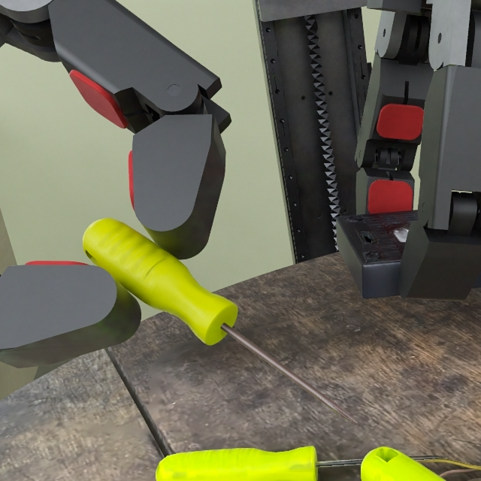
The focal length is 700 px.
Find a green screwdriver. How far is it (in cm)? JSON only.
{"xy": [120, 240], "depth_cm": 31.0}
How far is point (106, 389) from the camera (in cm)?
49.0
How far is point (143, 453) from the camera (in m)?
0.415
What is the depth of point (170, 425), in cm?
43.2
